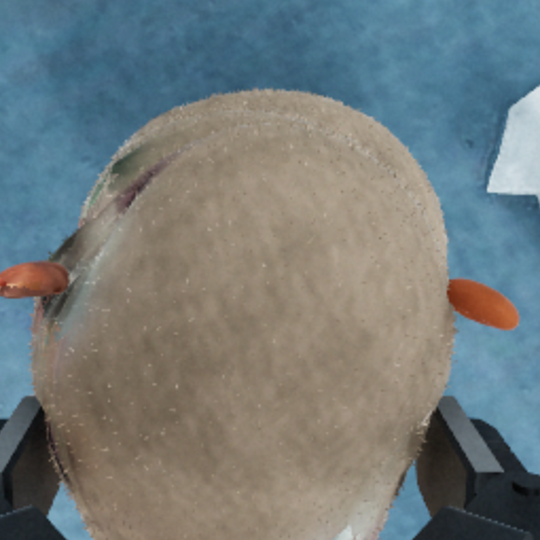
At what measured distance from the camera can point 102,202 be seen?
0.21 m

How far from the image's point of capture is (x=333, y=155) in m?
0.15

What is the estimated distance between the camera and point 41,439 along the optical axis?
0.509 ft

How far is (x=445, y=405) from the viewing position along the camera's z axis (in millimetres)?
165

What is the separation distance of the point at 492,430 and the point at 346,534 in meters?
0.04

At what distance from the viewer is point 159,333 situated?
5.22 inches

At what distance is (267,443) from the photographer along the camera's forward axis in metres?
0.13

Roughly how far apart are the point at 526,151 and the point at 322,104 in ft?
0.51

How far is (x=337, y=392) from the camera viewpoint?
134 millimetres

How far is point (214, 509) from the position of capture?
0.446 ft

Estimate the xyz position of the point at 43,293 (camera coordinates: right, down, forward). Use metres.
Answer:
(-0.047, 0.005, 0.158)

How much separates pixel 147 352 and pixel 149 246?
2.1 centimetres

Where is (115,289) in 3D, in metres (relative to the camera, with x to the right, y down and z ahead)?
(-0.029, 0.003, 0.142)

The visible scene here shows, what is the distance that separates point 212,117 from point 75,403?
10.6 cm

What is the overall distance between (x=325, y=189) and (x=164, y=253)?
32 mm

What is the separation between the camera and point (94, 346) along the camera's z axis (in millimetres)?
141

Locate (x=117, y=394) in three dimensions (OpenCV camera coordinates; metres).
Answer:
(-0.027, 0.022, 0.136)

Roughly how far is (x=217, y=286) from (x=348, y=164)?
0.129 feet
